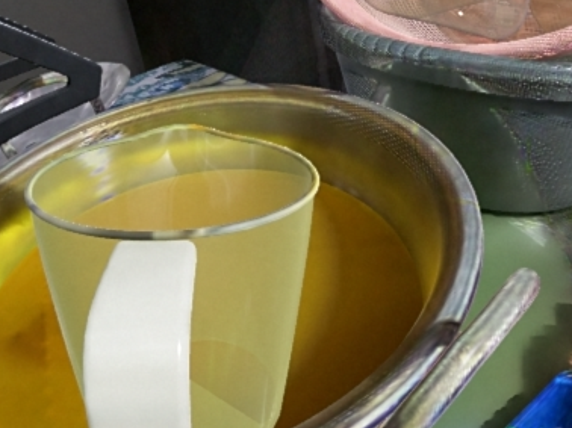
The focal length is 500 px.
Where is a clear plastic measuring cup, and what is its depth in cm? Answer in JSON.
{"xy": [185, 368], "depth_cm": 8.5}
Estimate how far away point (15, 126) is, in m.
0.183
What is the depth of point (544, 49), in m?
0.238
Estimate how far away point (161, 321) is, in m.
0.087
